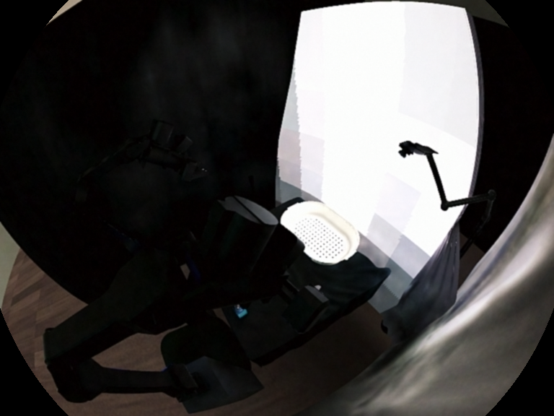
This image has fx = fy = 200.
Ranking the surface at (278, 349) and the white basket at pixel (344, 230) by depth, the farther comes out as the white basket at pixel (344, 230).
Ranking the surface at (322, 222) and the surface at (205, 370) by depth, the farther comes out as the surface at (322, 222).
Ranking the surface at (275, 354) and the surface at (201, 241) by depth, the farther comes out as the surface at (275, 354).
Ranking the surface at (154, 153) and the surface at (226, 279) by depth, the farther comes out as the surface at (154, 153).
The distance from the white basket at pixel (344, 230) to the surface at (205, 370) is 677 mm.
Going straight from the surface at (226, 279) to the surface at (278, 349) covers 427 mm.
